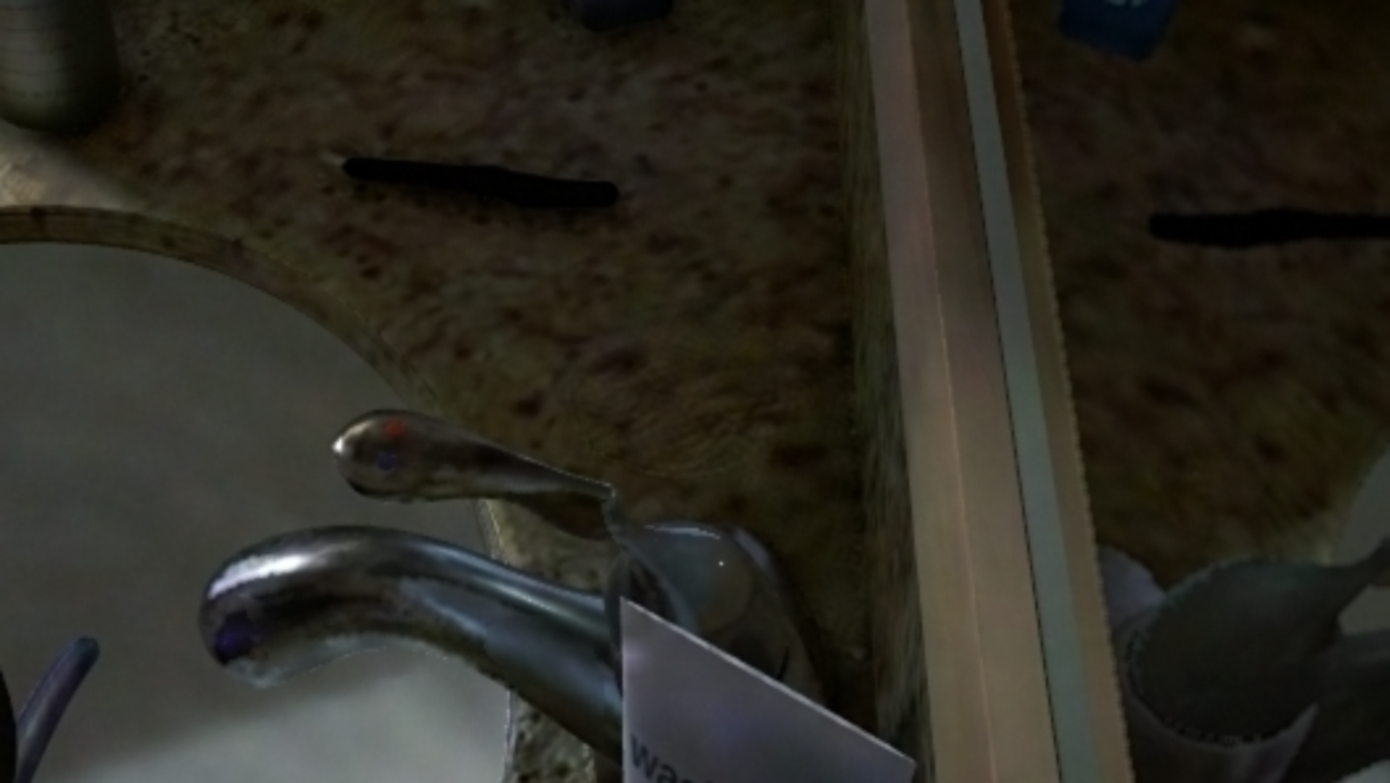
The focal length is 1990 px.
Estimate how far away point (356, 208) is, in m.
0.723
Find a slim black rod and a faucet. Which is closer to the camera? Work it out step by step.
Slim black rod: at (419, 174), depth ≈ 72.4 cm
Faucet: at (340, 605), depth ≈ 50.2 cm
Depths: 50.2 < 72.4
Answer: faucet
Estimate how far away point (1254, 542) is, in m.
0.293
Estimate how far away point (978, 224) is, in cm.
51.7
